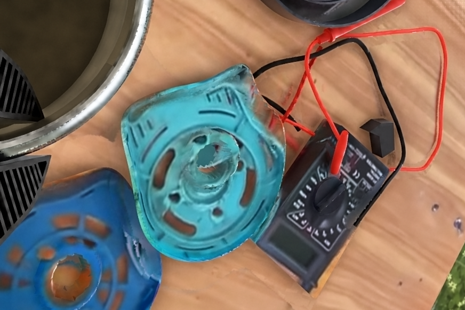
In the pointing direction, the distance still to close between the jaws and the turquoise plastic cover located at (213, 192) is 243 millimetres.
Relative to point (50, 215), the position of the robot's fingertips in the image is higher.
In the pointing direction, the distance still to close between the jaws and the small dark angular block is 329 millimetres.
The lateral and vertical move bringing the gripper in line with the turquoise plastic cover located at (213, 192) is 15 millimetres right and 43 millimetres down.
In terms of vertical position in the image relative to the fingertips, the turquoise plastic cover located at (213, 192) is further down.
